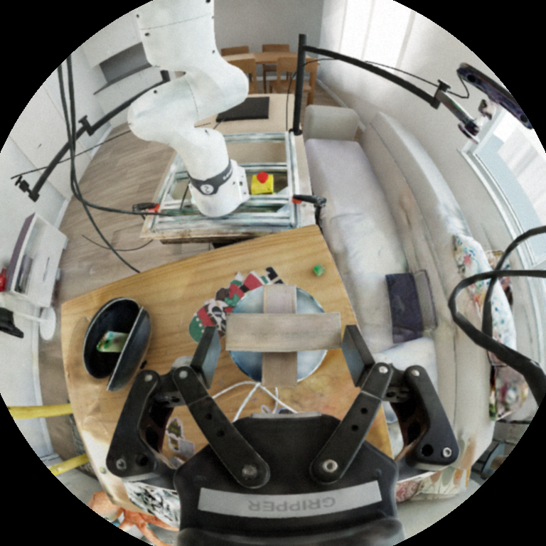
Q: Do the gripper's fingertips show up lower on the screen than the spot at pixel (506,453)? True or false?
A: False.
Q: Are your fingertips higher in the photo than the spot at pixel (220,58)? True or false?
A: False.
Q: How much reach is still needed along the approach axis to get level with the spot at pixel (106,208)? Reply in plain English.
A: For the fingertips to be even with the spot at pixel (106,208), the arm must advance 0.155 m.
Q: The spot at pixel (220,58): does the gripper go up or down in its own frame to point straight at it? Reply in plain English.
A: To aim directly at the spot at pixel (220,58), the end effector must shift, in its own frame, up.
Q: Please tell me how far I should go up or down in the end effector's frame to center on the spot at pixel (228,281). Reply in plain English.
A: For the arm to point straight at the spot at pixel (228,281), its up/down shift in the gripper frame is 0.049 m down.
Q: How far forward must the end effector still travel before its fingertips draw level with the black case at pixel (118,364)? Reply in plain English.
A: Counting only the direction the gripper points, the black case is ahead of the jaw tips by 0.023 m.
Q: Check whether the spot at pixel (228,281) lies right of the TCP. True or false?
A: false
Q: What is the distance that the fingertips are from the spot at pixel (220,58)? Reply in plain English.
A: Distance from the claw tips to the spot at pixel (220,58) is estimated at 0.415 m.
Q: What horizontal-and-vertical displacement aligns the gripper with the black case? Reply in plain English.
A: To face the black case head-on, the hand should translate 0.219 m to the left and 0.107 m down.
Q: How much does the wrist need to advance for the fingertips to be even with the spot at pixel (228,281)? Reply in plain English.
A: In the pointing direction, the distance still to close between the jaws and the spot at pixel (228,281) is 0.170 m.
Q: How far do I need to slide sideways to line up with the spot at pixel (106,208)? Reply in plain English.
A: Taken left-right from the claw, the spot at pixel (106,208) is located 0.280 m to the left.
